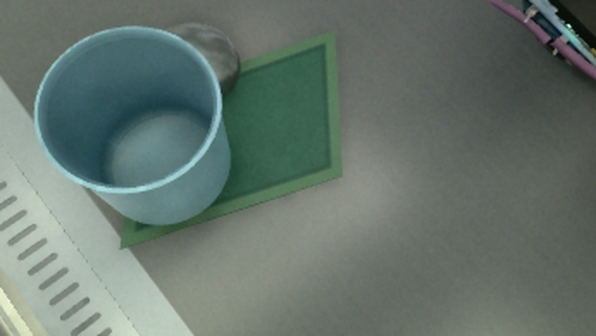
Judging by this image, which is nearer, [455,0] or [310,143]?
[310,143]

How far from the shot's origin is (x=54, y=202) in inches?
12.92

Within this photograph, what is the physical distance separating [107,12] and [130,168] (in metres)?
0.12

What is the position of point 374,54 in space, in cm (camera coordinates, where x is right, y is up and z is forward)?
(5.4, 8.0, 37.0)

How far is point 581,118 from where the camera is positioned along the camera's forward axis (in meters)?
0.36

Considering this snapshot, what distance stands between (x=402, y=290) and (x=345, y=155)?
0.09 m

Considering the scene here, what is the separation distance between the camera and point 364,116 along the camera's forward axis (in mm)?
355

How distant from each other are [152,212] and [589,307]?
27.2cm

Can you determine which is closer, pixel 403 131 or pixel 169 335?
pixel 169 335

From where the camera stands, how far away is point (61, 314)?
0.31 metres

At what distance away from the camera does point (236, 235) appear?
32.7cm

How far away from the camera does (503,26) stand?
1.255 feet

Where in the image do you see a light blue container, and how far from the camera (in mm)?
(99, 126), 314 mm

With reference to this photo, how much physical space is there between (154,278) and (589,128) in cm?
30.9

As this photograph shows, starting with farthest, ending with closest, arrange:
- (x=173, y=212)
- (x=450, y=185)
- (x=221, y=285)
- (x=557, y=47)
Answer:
(x=557, y=47), (x=450, y=185), (x=221, y=285), (x=173, y=212)

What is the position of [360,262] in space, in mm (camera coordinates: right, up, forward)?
(39, -59, 326)

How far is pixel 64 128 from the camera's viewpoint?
0.27 meters

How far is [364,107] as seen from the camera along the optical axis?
0.36 meters
